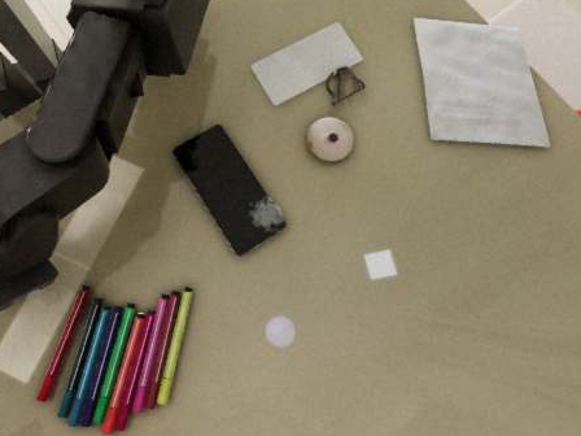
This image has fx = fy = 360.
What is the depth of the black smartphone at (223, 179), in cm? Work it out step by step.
Actual size: about 16.1 cm
Opposite edges: (196, 136), (263, 242)
Apparent size = sqrt((263 - 196)^2 + (242 - 136)^2) = 125 px
Distance = focal length * actual size / apparent size = 360 * 16.1 / 125 = 46.4 cm
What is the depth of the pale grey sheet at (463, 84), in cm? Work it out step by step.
Actual size: about 15.9 cm
Opposite edges: (425, 90), (531, 75)
Apparent size = sqrt((531 - 425)^2 + (90 - 75)^2) = 107 px
Distance = focal length * actual size / apparent size = 360 * 15.9 / 107 = 53.5 cm
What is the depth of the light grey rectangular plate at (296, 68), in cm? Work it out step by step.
Actual size: about 7.0 cm
Opposite edges: (295, 41), (317, 83)
Apparent size = sqrt((317 - 295)^2 + (83 - 41)^2) = 47 px
Distance = focal length * actual size / apparent size = 360 * 7.0 / 47 = 53.6 cm
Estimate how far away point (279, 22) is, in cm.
52.0
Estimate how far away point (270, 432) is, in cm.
40.6
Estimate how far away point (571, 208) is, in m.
0.482
